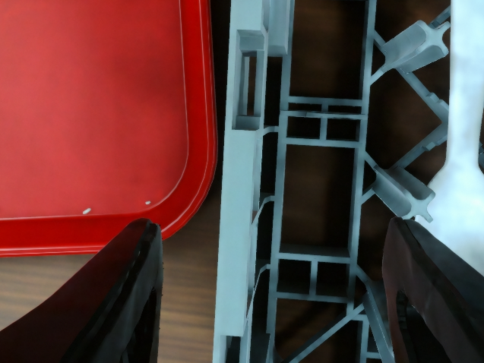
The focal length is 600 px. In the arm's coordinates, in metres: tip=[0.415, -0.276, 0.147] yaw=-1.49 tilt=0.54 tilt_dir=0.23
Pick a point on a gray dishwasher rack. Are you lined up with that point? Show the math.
Gray dishwasher rack: at (273, 26)
Where the gripper would land: (294, 163)
Offset right in the picture: about -0.008 m
Offset up in the picture: about 0.056 m
Picture right, in the arm's axes = (cos(yaw), sin(yaw)) = (cos(-1.49), sin(-1.49)) = (0.081, -0.997)
Picture up, in the arm's axes = (-sin(yaw), cos(yaw)) = (0.997, 0.081)
Move = offset right * picture right + offset up * picture up = -0.008 * (0.081, -0.997) + 0.056 * (0.997, 0.081) = (0.055, 0.013) m
New position = tip + move = (0.415, -0.276) + (0.055, 0.013) = (0.470, -0.263) m
Length of the move = sqrt(0.055^2 + 0.013^2) = 0.057 m
Lined up (within 0.02 m)? 0.057 >= 0.02, so no
